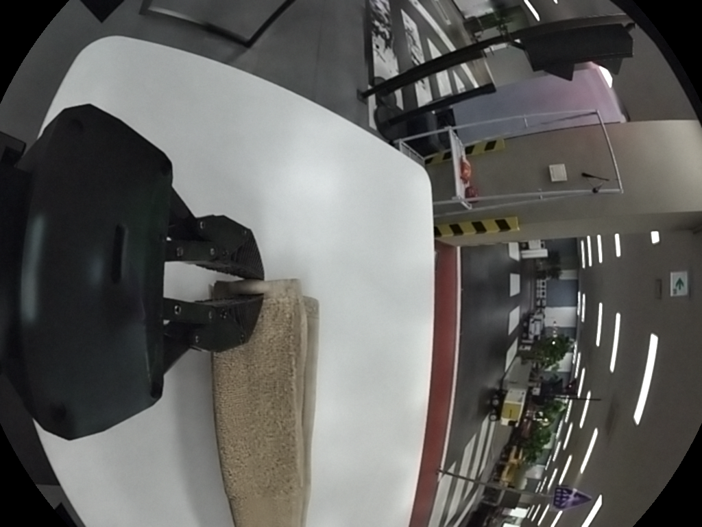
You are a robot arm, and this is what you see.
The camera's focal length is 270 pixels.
The rack at pixel column 456, row 147 has a depth from the camera of 166 cm.
Between the surface at column 415, row 114 and the surface at column 256, row 215, the more distant from the lens is the surface at column 415, row 114.
The surface at column 276, row 174 appears at a camera distance of 26 cm.
In camera coordinates, the surface at column 240, row 91 has a depth of 22 cm.
Comparing the surface at column 364, row 215 with the surface at column 223, row 130, the object at greater depth is the surface at column 364, row 215.
The camera's distance to the surface at column 179, row 95 comes out to 18 cm.
